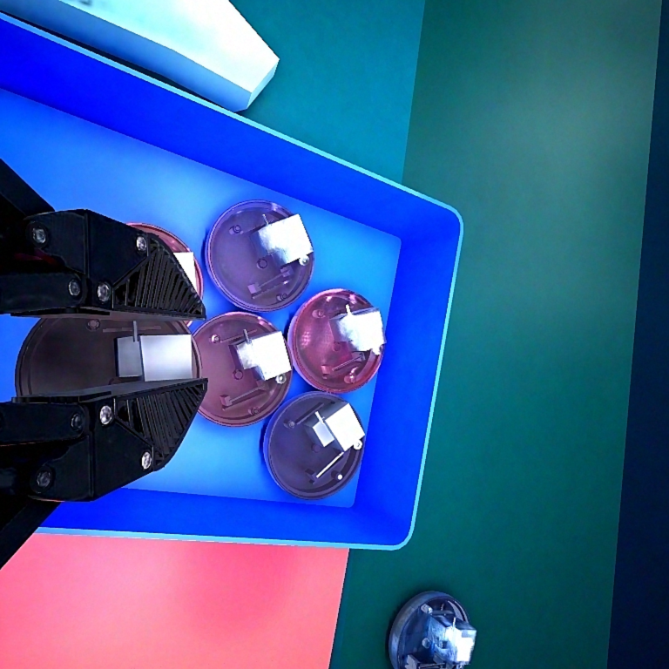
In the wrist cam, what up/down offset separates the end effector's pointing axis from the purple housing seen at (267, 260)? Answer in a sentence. Shift 57 mm up to line up.
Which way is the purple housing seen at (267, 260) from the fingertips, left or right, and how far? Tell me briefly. Around 2 mm to the right.
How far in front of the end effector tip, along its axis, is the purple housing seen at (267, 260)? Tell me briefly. Around 114 mm forward.
